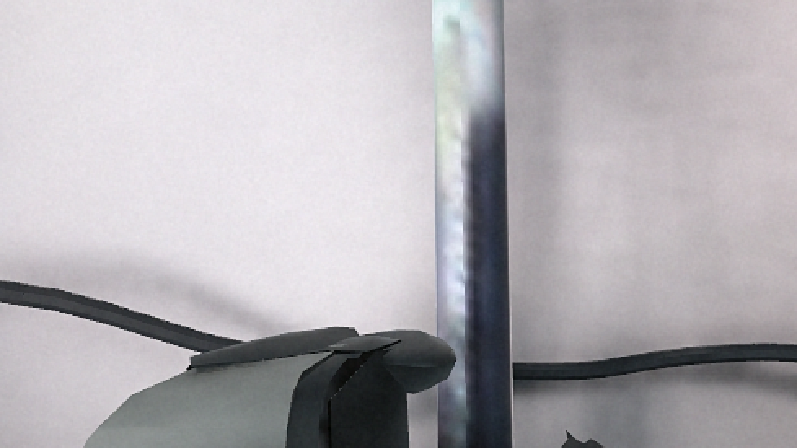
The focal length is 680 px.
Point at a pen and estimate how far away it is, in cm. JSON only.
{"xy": [471, 155], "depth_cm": 9.5}
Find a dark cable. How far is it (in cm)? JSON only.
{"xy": [752, 355], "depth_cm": 13.8}
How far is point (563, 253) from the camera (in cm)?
14.8
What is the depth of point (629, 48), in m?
0.155
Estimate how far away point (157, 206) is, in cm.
14.9
